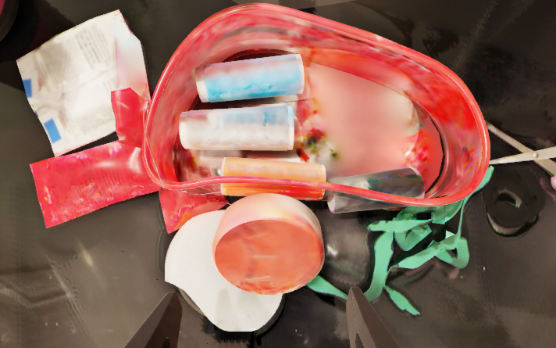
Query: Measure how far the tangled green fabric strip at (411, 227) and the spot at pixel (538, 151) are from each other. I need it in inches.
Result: Roughly 3.4 inches
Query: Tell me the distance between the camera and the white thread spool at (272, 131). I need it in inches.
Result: Roughly 5.5 inches
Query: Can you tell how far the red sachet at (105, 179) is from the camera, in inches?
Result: Roughly 6.4 inches
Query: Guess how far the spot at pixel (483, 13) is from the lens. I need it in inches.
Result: Roughly 7.1 inches
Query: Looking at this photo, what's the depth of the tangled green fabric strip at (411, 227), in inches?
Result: Roughly 6.3 inches
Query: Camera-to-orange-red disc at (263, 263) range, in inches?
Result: Roughly 5.2 inches
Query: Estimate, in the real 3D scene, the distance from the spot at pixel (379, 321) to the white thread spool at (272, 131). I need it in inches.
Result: Roughly 3.5 inches
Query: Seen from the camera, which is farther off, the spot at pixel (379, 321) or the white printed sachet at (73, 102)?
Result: The white printed sachet at (73, 102)
